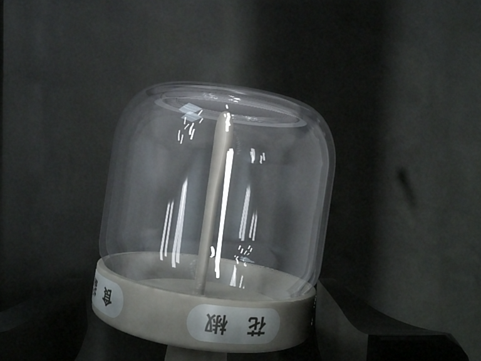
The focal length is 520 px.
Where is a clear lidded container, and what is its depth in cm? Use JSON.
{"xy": [224, 207], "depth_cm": 15.2}
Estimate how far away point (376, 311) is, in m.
0.15
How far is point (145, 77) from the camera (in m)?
0.22
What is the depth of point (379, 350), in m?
0.12
